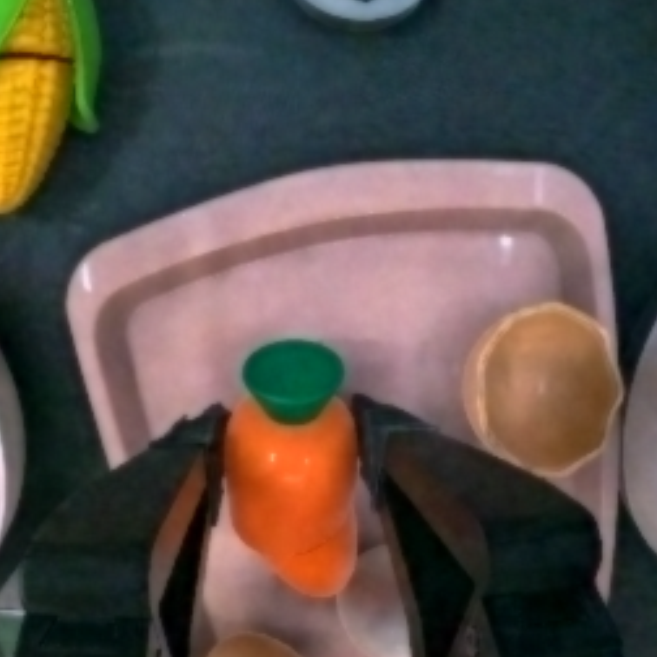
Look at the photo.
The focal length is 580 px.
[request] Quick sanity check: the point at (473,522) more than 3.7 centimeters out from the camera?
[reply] yes
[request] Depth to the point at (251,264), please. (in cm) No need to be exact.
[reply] about 16 centimeters
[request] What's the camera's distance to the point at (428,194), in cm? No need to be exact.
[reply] about 15 centimeters
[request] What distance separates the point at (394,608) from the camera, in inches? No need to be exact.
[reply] about 6 inches
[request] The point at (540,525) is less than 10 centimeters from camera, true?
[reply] yes
